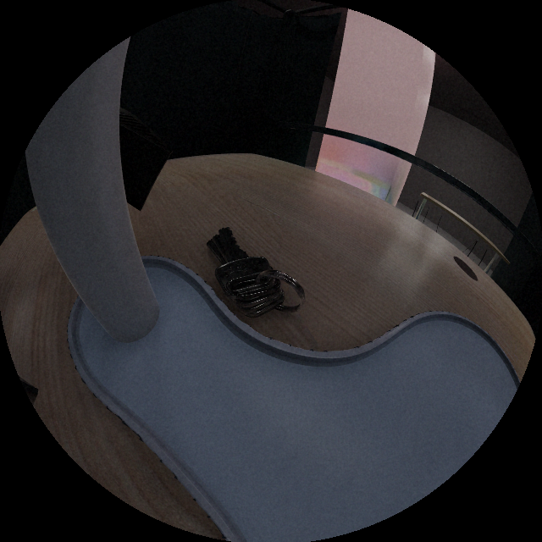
**Question:** Which is nearer in depth, the spot at (212,453) or the spot at (157,280)?
**Answer:** the spot at (212,453)

**Question:** How far is the spot at (301,390) from where the picture was taken?
**Answer:** 4.0 centimetres

**Question:** please estimate depth for the spot at (170,152)
**Answer:** 5.0 centimetres

**Question:** What's the depth to the spot at (450,375)?
**Answer:** 4.2 centimetres

**Question:** Calculate the distance from the spot at (301,390) to the spot at (170,152).
**Answer:** 8.4 centimetres

